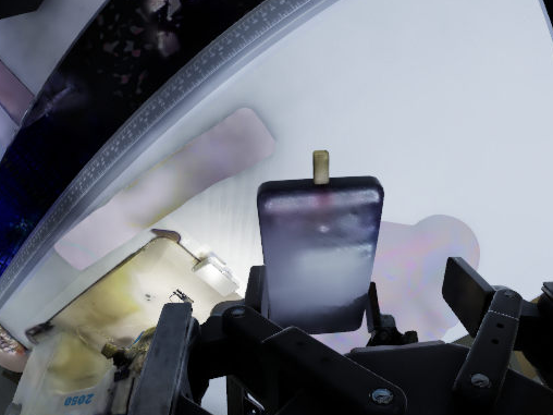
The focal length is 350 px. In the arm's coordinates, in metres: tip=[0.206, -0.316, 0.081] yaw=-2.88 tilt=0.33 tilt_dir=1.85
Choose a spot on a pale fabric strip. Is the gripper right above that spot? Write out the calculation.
Pale fabric strip: pixel (155, 185)
Where the gripper would land: (340, 206)
Error right in the image: about -0.173 m
Error up in the image: about -0.058 m, after correcting for the viewing angle (in raw pixels, the point is above the landing spot)
Image right, in the arm's axes = (cos(yaw), sin(yaw)) = (cos(-2.88), sin(-2.88)) = (-0.966, -0.259)
Image up, in the arm's axes = (-sin(yaw), cos(yaw)) = (0.259, -0.966)
Move = error right * image right + error up * image up = -0.173 * (-0.966, -0.259) + (-0.058) * (0.259, -0.966) = (0.152, 0.101) m
New position = tip + move = (0.206, -0.316) + (0.152, 0.101) = (0.358, -0.215) m
Length of the move = sqrt(0.152^2 + 0.101^2) = 0.182 m
Lined up (within 0.02 m)? 0.182 >= 0.02, so no
